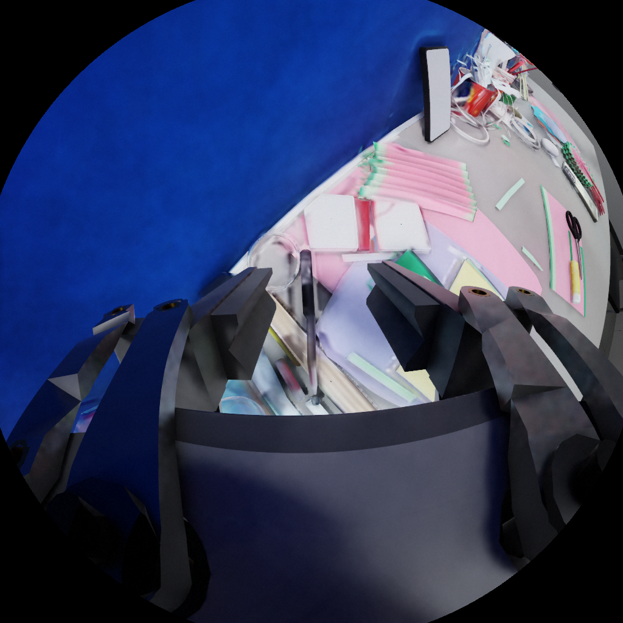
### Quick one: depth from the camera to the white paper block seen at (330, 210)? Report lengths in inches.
8.4 in

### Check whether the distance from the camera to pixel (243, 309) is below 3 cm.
no

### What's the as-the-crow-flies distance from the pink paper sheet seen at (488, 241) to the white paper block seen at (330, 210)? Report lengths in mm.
202 mm

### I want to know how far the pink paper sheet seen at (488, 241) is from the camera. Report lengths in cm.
21.6 cm

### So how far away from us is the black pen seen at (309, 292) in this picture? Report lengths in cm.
20.7 cm

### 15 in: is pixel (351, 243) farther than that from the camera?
no

